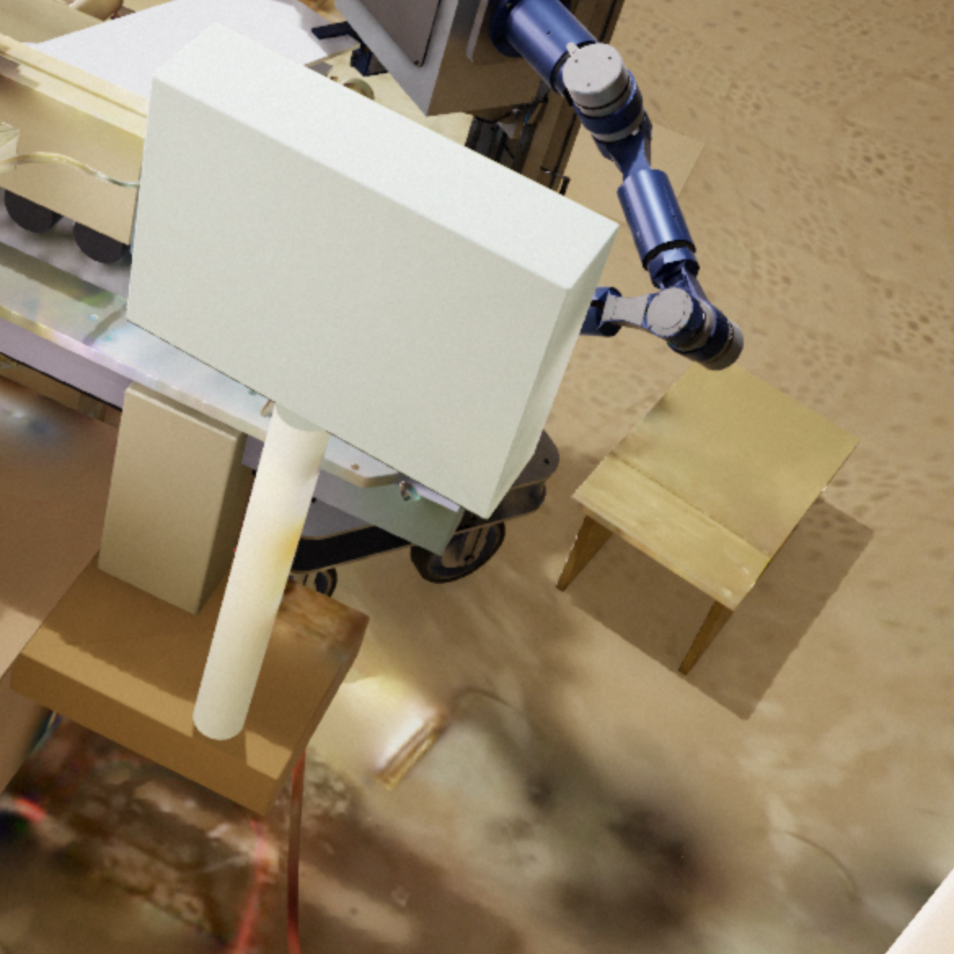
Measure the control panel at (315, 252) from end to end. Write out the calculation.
Physical span ≈ 45.4 cm
Edge pixels: (142, 165), (562, 377)
Apparent span = √((562 − 142)² + (377 − 165)²) = 470 px
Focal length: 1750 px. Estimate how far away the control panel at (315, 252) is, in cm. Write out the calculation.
Depth = focal length × physical span ÷ apparent span = 1750 × 45.4 ÷ 470 = 169.0 cm
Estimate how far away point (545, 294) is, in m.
1.53
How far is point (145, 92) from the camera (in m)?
2.57
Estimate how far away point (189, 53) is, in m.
1.66
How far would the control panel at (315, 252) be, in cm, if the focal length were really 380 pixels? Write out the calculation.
Depth = focal length × physical span ÷ apparent span = 380 × 45.4 ÷ 470 = 36.7 cm
